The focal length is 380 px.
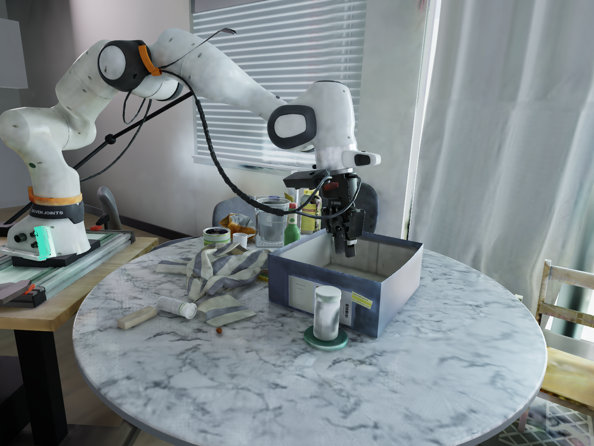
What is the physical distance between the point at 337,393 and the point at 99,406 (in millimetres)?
1377

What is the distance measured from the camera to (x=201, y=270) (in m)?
0.94

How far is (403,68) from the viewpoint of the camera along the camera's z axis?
2109 millimetres

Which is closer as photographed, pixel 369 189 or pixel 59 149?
pixel 59 149

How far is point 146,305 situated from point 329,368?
0.44m

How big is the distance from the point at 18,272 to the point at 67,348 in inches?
45.49

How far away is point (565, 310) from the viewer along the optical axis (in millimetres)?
1560

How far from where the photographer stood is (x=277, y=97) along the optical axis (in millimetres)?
885

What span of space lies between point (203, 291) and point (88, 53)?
60.8 centimetres

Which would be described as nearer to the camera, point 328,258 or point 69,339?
point 328,258

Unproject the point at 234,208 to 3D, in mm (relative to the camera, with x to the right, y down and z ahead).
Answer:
(-294, -68, 1782)

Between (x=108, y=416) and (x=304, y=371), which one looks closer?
(x=304, y=371)

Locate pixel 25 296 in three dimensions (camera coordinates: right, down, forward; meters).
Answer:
(-0.611, 0.166, 0.860)

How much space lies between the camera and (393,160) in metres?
2.24

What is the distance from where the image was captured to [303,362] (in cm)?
66.7

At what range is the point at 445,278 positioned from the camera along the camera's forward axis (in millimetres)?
1052

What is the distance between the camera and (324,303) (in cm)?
70.4
